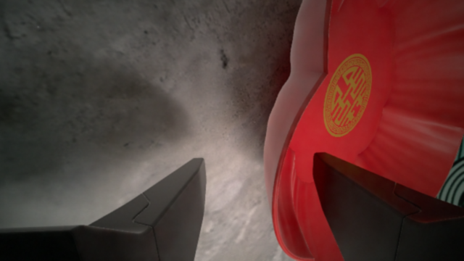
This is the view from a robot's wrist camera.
- need to line up on the surface at column 302, row 54, how much each way
Measure in centimetres.
- 1.6cm right, then 4.1cm up
- The surface at column 225, row 160 within 2cm of the fingers' ends?
- No
- how far ahead of the gripper tips is the surface at column 302, row 54 along its axis
Measure in centimetres.
- About 1.5cm
